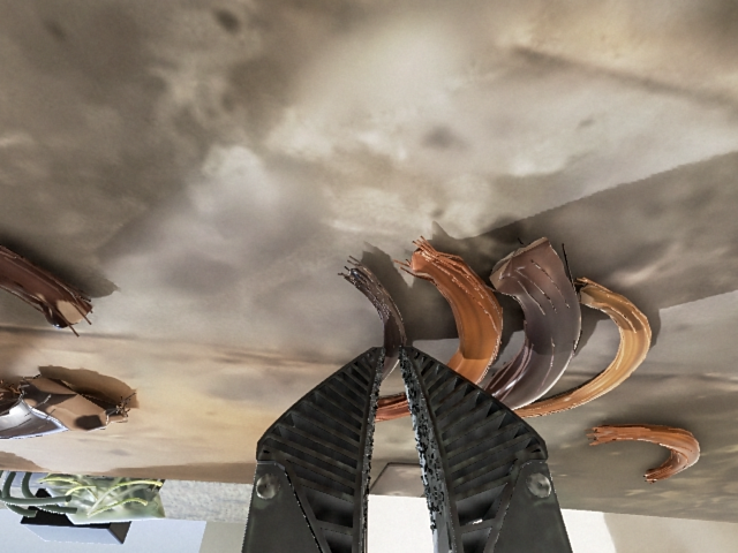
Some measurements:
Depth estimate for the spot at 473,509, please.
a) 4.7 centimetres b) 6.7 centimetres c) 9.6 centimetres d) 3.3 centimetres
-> c)
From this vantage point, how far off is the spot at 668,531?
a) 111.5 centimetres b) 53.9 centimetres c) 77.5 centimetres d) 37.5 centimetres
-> b)
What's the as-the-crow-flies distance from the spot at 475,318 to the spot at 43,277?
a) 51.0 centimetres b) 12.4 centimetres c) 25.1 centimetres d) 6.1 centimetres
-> b)
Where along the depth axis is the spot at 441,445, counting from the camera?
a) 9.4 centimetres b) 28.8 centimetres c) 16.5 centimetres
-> a)
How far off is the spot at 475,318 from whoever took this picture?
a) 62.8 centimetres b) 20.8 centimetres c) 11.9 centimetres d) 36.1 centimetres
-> c)
